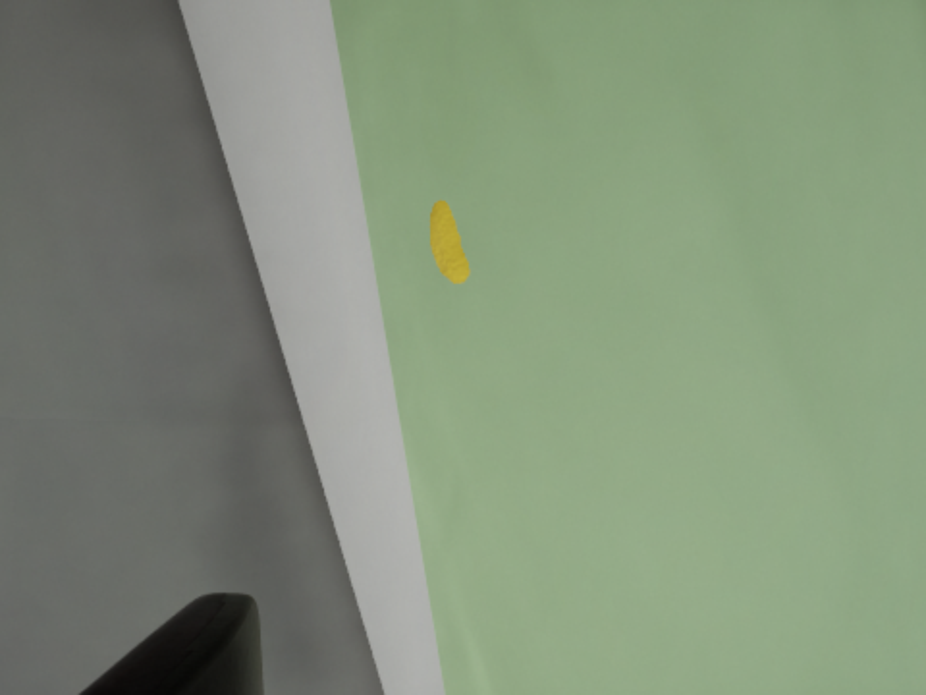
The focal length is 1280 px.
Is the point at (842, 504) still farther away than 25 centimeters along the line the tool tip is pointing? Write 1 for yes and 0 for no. 0
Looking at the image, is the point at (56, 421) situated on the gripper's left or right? left
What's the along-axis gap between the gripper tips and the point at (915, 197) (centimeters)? ~12.1 centimeters
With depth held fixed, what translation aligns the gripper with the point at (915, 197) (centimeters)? right by 5.1 centimeters, then up by 1.4 centimeters
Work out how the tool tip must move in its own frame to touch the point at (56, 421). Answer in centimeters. left by 21.9 centimeters, then down by 14.0 centimeters, then forward by 36.4 centimeters
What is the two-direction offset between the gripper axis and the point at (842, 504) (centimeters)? right by 4.3 centimeters, then down by 5.1 centimeters
